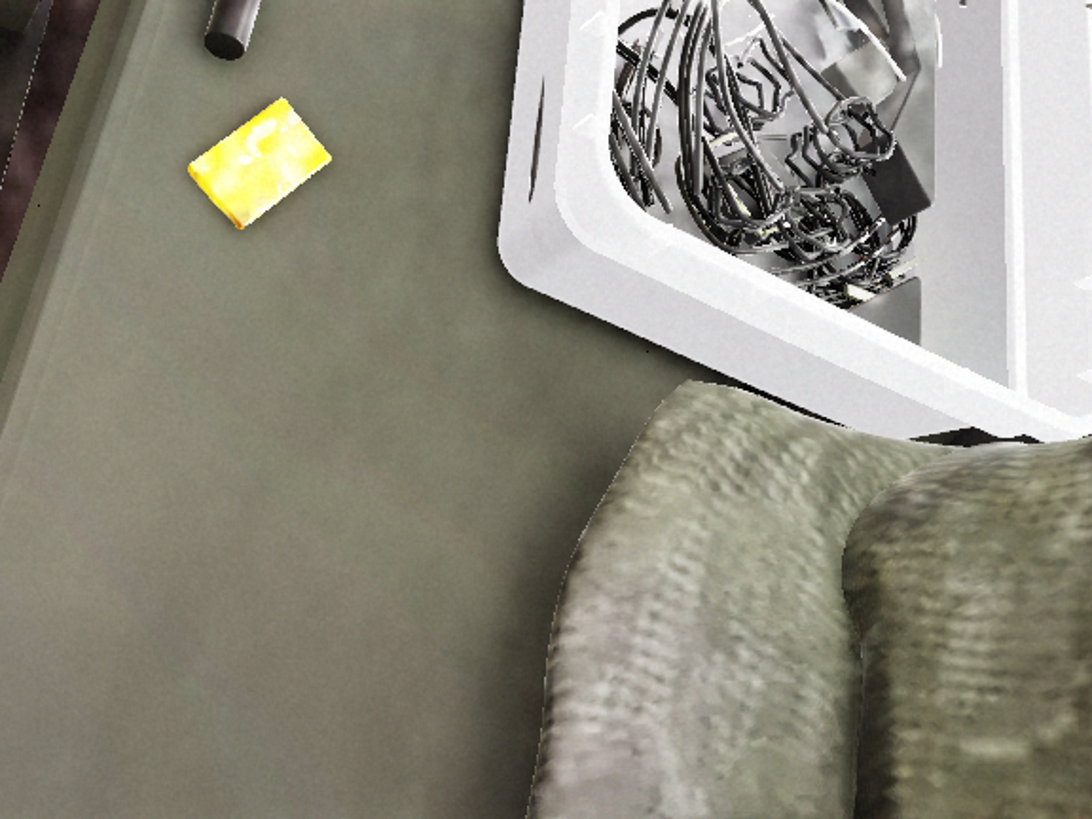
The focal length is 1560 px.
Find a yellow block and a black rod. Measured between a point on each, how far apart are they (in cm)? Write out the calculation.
Yellow block: at (247, 160), depth ≈ 88.4 cm
Black rod: at (234, 25), depth ≈ 88.6 cm
Gap in the image plane ≈ 7.7 cm
Depth gap = 88.6 - 88.4 = 0.2 cm
Distance = √(gap in the image plane² + depth gap²) = √(7.7² + 0.2²) = 7.7 cm
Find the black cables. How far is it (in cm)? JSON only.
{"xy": [903, 59], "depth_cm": 113.7}
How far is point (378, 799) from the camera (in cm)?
80.7
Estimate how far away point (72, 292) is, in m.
0.818
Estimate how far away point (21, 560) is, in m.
0.762
